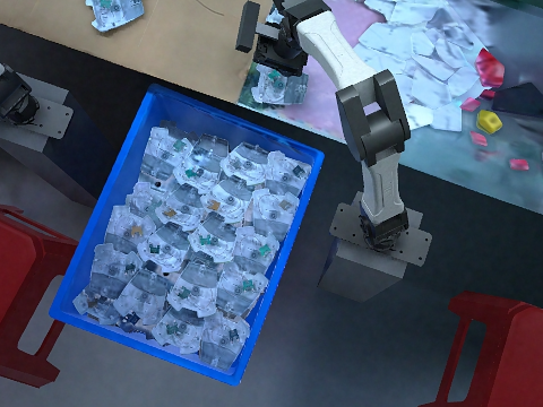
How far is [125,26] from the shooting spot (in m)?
1.605

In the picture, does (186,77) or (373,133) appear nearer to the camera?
(373,133)

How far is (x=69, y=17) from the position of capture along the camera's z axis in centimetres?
160.9

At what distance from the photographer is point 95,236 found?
1.607m

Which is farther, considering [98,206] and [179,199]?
[179,199]

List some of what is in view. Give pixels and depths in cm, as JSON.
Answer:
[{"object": "plastic shell", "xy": [230, 165], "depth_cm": 168.2}]

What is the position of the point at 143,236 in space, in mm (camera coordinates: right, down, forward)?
(-279, 73, 1666)

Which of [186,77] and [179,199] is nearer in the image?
[186,77]

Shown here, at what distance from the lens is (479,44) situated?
1.596 m

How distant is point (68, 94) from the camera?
1592mm

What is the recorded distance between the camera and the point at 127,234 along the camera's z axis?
166.7 centimetres

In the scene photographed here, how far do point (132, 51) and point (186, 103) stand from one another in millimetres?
153

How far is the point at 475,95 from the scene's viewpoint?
157.4 cm

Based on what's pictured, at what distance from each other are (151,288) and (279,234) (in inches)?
11.82

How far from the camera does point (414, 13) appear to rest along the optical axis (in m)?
1.593

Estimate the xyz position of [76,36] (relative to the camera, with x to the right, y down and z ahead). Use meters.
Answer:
(-0.405, -0.347, 1.601)

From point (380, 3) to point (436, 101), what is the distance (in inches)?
9.57

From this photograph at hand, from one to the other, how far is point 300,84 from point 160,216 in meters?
0.416
